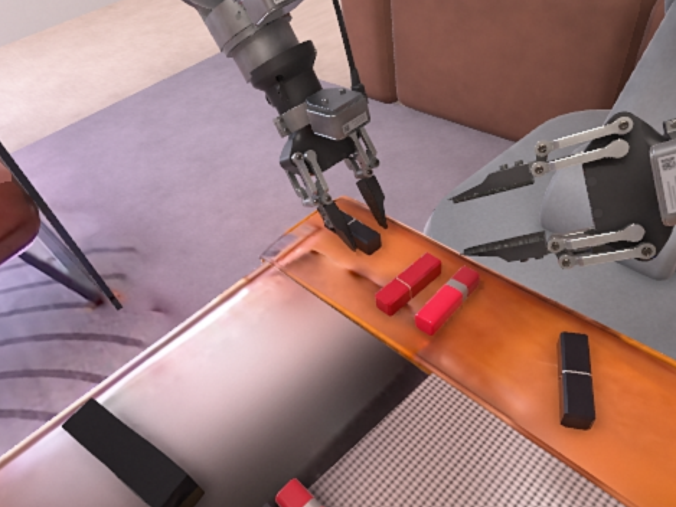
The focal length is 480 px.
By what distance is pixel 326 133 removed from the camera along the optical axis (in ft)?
1.403

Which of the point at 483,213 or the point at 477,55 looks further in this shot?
the point at 477,55

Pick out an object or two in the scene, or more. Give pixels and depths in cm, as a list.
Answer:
- black box (175, 488): 32.6 cm
- black lipstick (572, 399): 34.6 cm

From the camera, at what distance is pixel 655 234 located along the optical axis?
0.294 m

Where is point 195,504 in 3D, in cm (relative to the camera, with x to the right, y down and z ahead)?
(-10.7, 18.9, 35.0)

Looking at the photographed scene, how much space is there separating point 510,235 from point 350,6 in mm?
1026

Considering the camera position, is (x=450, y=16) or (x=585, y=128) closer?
(x=585, y=128)

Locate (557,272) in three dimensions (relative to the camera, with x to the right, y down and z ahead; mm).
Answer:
(315, 30, 689)

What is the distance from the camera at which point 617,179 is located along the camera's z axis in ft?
0.975

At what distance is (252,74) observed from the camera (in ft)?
1.457

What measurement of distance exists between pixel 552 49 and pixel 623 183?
95.9 centimetres

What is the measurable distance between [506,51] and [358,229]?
89.7 cm

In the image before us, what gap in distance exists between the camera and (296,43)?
448 mm

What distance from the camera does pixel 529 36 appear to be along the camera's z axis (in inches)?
44.30

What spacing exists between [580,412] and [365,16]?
137.6 cm

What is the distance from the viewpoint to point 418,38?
1355 millimetres

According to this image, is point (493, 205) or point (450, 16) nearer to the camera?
point (493, 205)

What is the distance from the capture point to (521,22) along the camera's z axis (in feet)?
3.683
